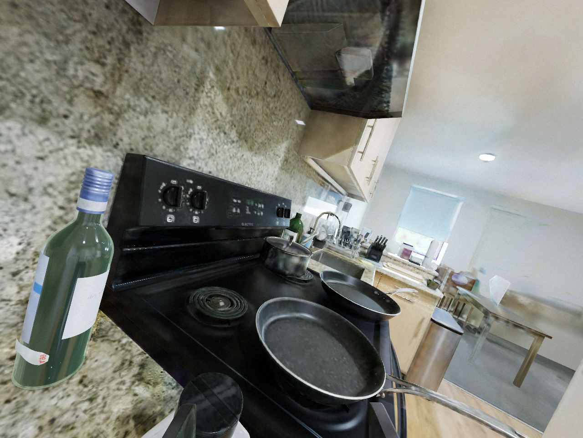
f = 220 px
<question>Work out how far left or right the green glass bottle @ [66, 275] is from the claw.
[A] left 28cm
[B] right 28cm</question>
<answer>A</answer>
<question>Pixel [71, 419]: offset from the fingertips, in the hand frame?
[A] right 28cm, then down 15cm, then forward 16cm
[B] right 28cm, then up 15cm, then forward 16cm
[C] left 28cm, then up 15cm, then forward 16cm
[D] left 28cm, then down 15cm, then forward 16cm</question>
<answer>D</answer>
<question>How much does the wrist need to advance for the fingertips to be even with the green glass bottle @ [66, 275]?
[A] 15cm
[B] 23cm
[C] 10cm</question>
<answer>A</answer>
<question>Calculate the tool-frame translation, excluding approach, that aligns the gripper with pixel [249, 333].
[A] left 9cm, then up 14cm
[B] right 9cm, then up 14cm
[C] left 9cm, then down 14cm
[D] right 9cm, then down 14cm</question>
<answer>C</answer>
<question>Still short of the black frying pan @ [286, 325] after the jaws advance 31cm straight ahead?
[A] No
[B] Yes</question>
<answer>B</answer>
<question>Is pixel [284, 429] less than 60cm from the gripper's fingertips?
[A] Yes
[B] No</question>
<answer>A</answer>
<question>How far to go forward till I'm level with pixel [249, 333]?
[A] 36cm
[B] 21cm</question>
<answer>A</answer>
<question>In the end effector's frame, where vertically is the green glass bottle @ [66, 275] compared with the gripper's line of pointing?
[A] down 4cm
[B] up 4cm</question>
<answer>B</answer>
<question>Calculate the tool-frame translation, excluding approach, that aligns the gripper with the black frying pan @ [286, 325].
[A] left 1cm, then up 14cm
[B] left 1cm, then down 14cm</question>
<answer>B</answer>
